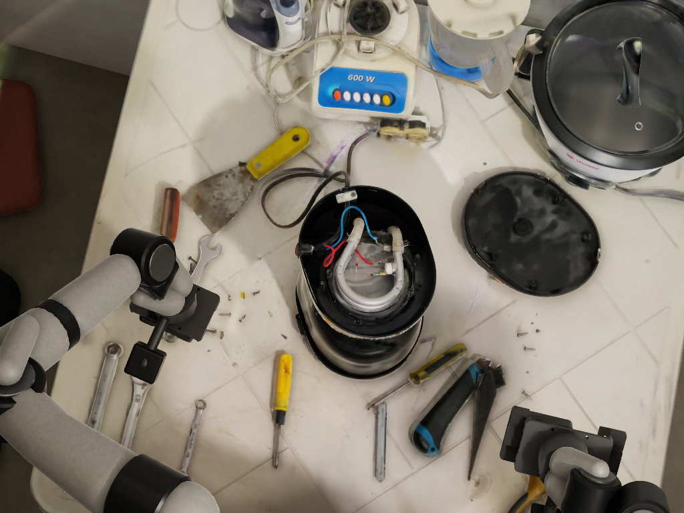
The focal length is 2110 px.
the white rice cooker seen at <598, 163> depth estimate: 2.76 meters
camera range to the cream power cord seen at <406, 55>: 2.87 meters
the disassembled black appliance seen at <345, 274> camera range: 2.66 meters
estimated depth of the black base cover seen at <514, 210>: 2.92 meters
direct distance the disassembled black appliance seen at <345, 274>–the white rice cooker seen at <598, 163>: 0.37 meters
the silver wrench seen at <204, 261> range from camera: 2.89 meters
